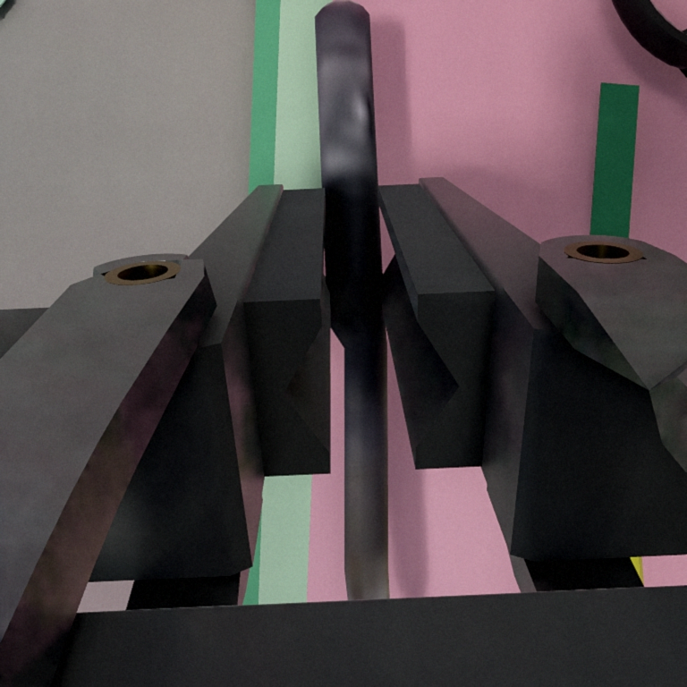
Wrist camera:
Input: distance from camera to the dark green paper strip at (620, 104)?
Output: Approximately 13.7 cm
Input: distance from camera to the black pen at (337, 121)?
Output: Approximately 11.1 cm
Input: distance from camera to the spot at pixel (666, 177)?
Output: Approximately 13.8 cm
Input: distance from camera to the spot at pixel (256, 414)?
Output: Approximately 6.3 cm
Input: distance from camera to the spot at pixel (142, 447)?
Output: Approximately 3.3 cm
Input: distance from camera to the spot at pixel (490, 384)?
Output: Approximately 6.1 cm
